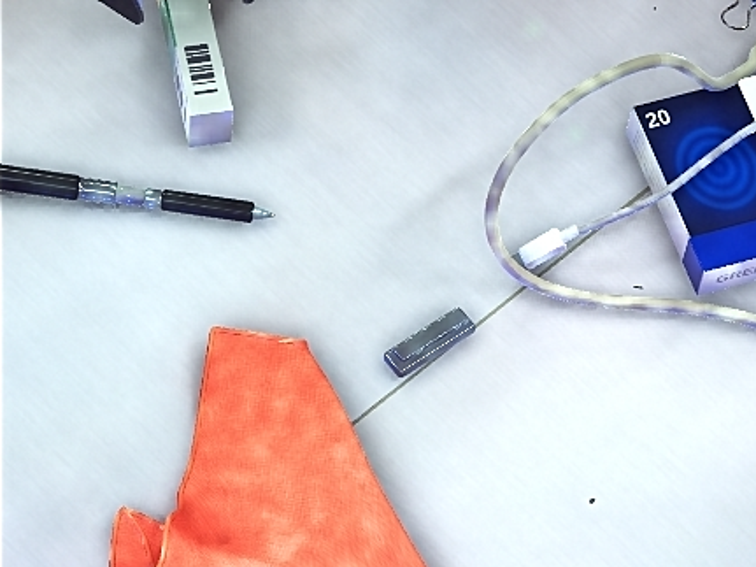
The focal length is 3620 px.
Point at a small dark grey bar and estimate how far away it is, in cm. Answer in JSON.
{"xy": [442, 336], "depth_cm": 162.7}
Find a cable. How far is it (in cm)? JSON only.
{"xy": [553, 246], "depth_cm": 165.0}
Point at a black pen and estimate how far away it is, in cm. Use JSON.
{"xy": [95, 190], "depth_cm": 164.4}
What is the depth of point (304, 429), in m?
1.589
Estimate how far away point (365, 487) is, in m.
1.575
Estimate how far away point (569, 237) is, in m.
1.652
